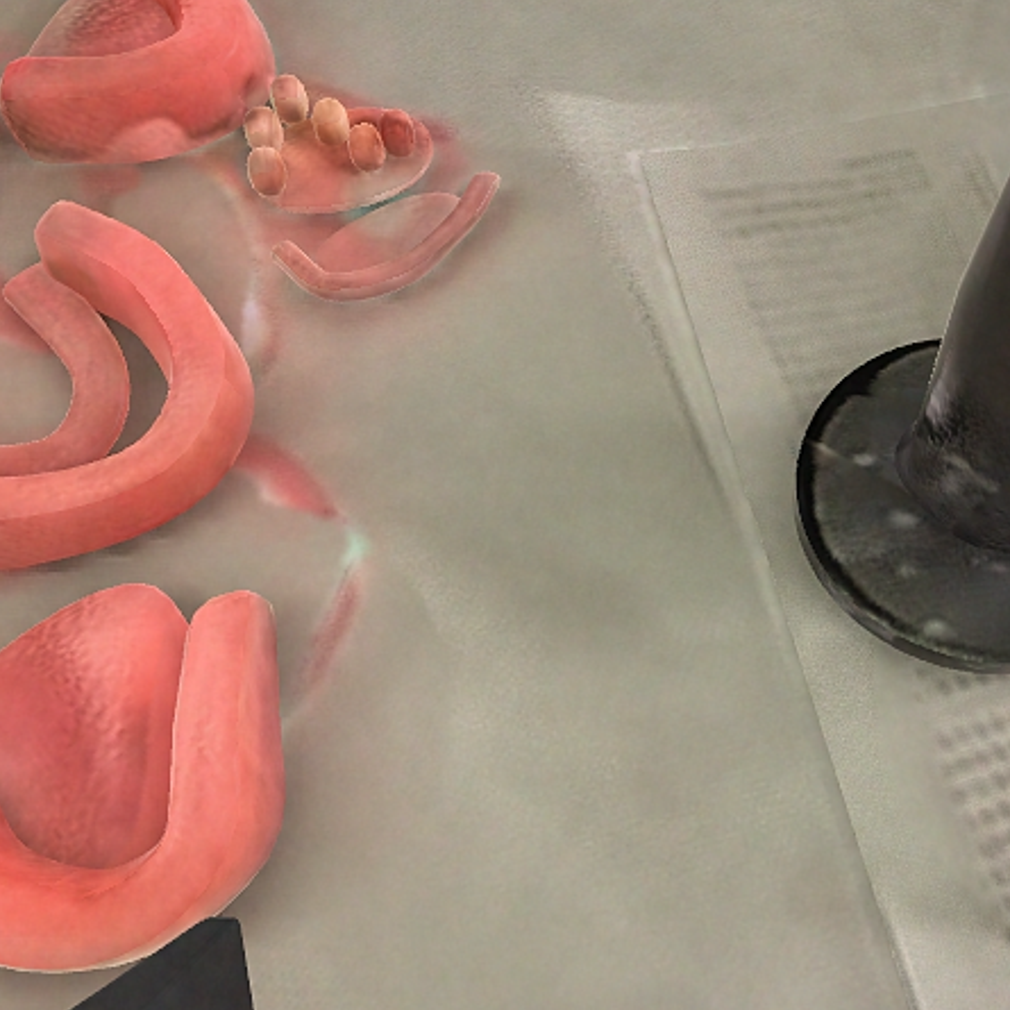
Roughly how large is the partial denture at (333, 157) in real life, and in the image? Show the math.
True size ≈ 3.4 cm
Edge pixels: (245, 129), (414, 183)
Size in pixels = √((414 - 245)² + (183 - 129)²) = 177 px
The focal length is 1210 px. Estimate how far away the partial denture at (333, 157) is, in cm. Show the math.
Depth = focal length · true size / size in pixels = 1210 · 3.4 / 177 = 23.2 cm
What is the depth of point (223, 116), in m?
0.244
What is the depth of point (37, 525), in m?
0.194
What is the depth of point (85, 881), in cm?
17.0
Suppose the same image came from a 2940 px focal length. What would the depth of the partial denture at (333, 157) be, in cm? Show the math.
Depth = focal length · true size / size in pixels = 2940 · 3.4 / 177 = 56.5 cm
